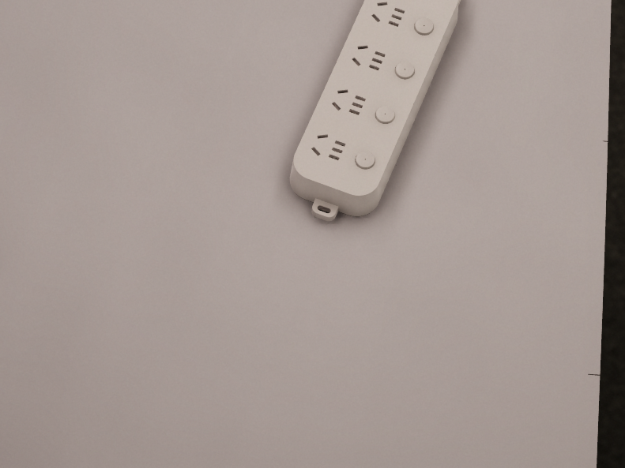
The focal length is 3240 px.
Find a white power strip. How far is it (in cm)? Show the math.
Location: (355, 176)
Opposite edges: (332, 71), (419, 109)
Size in pixels = sqrt((419 - 332)^2 + (109 - 71)^2) = 95 px
Physical size ≈ 7.2 cm
Depth = focal length * physical size / size in pixels = 3240 * 7.2 / 95 = 245.6 cm
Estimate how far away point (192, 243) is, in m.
2.385
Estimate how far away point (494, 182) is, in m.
2.428
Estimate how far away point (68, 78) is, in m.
2.450
